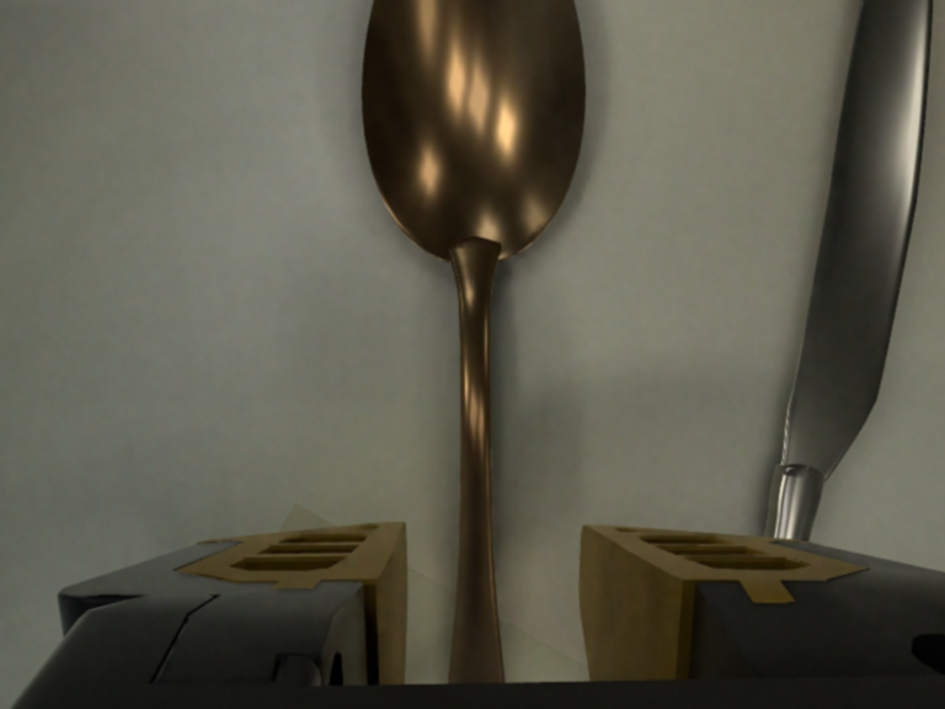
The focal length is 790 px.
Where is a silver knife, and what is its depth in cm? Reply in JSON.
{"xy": [890, 28], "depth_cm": 16.2}
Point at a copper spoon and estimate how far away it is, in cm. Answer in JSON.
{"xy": [441, 84], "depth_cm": 16.2}
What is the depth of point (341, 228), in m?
0.17
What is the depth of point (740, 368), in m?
0.17
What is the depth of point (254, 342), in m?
0.17
